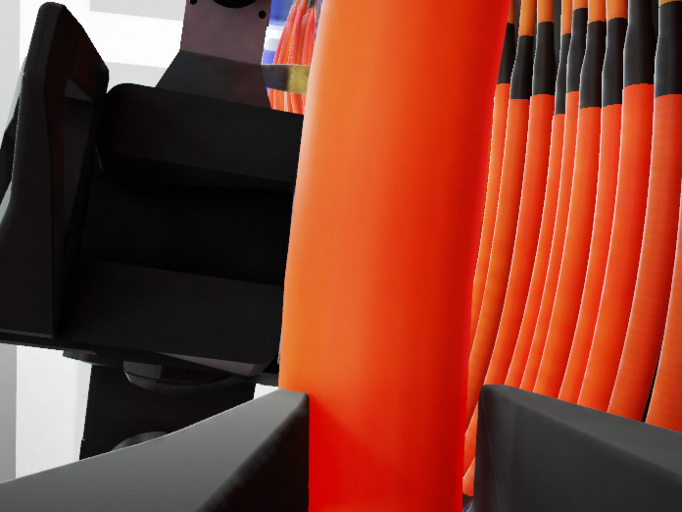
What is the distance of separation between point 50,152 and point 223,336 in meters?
0.071

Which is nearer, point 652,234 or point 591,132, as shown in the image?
point 652,234

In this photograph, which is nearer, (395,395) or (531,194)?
(395,395)

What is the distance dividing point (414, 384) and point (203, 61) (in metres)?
0.189

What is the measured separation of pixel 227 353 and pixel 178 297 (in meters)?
0.018

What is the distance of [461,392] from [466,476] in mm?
650

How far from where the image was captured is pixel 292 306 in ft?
0.238

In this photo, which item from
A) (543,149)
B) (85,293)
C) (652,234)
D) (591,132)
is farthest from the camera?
(543,149)

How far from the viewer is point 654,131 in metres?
0.414

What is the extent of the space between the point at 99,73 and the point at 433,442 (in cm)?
13.6

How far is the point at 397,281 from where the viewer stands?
0.068m

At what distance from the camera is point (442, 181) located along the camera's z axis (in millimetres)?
69

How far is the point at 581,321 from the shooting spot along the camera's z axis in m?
0.483

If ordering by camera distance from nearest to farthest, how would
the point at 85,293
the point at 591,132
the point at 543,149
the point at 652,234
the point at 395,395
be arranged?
the point at 395,395 → the point at 85,293 → the point at 652,234 → the point at 591,132 → the point at 543,149

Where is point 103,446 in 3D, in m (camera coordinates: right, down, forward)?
(-0.084, 0.067, 0.274)

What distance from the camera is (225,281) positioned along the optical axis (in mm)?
191

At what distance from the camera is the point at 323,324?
0.069m

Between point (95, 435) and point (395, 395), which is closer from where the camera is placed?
point (395, 395)

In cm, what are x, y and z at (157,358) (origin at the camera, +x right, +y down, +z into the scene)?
(-4.8, 2.7, 20.2)

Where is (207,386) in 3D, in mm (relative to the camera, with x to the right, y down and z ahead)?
(-41, 40, 239)

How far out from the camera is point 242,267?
0.215 m

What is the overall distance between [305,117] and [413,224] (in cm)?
1.6

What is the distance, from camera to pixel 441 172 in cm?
6.9
